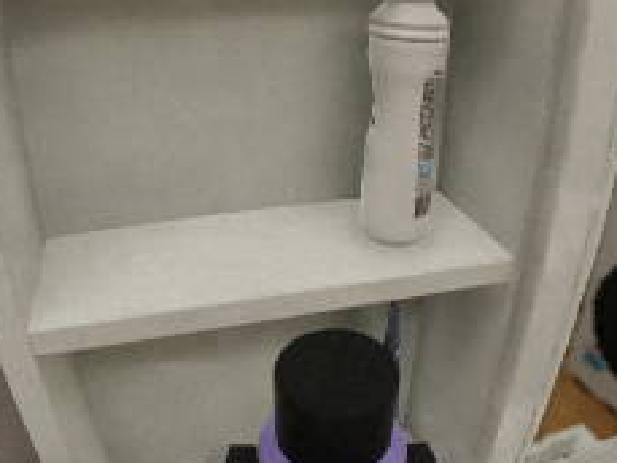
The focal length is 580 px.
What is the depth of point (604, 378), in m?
0.381
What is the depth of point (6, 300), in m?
0.233
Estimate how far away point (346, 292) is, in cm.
28.5
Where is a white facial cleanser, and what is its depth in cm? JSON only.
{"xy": [416, 44], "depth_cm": 24.9}
